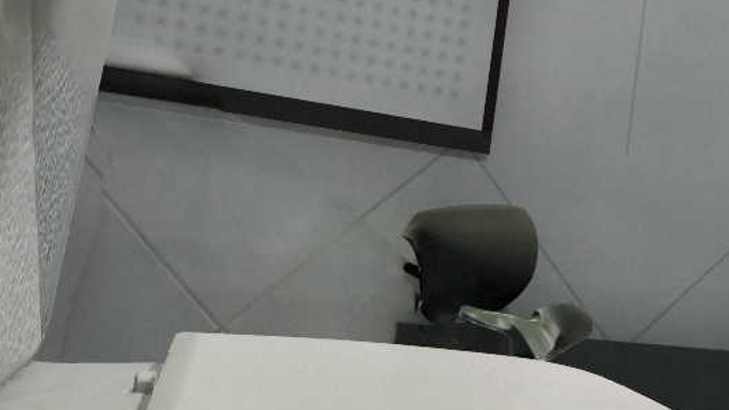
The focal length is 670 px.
[request] Give me the depth of the spot at pixel 298,395.
A) 435 mm B) 210 mm C) 102 mm
[reply] A
[request] Give me the depth of the spot at pixel 295,354.
A) 134 mm B) 272 mm C) 550 mm D) 1113 mm
[reply] C
[request] Give me the depth of the spot at pixel 14,178.
A) 407 mm B) 265 mm
[reply] A
[request] Give me the depth of the spot at pixel 135,73.
A) 1314 mm B) 841 mm C) 2054 mm
[reply] B
